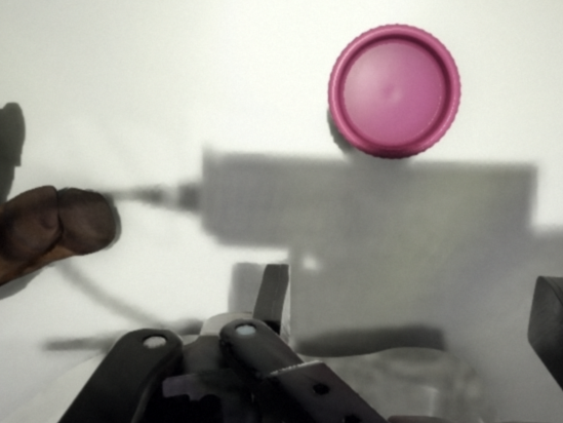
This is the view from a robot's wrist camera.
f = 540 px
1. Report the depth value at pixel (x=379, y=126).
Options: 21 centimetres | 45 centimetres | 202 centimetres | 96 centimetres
21 centimetres
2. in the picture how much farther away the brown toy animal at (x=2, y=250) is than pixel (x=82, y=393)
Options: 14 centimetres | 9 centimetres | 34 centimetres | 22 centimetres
14 centimetres
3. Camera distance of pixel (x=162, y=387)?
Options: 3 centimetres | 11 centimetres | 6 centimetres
11 centimetres
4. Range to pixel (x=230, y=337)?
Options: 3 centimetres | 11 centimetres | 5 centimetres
11 centimetres
